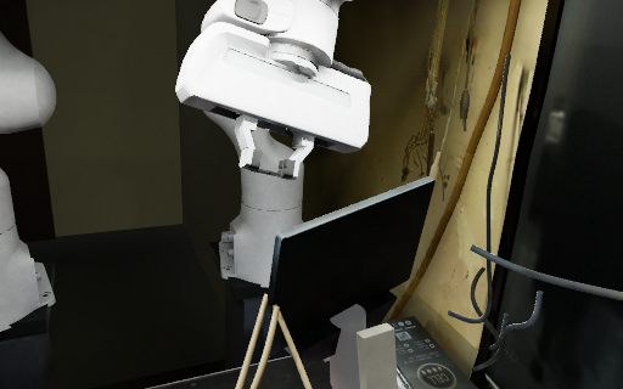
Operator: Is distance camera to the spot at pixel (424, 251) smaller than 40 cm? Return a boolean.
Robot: false
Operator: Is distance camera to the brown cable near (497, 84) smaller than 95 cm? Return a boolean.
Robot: true
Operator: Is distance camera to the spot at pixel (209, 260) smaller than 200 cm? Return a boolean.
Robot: false
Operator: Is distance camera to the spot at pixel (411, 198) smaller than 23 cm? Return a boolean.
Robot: false
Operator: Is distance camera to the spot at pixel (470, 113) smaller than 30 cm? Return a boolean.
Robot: false
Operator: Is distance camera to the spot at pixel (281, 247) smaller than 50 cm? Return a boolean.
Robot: true
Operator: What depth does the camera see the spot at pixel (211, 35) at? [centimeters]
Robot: approximately 42.9 cm
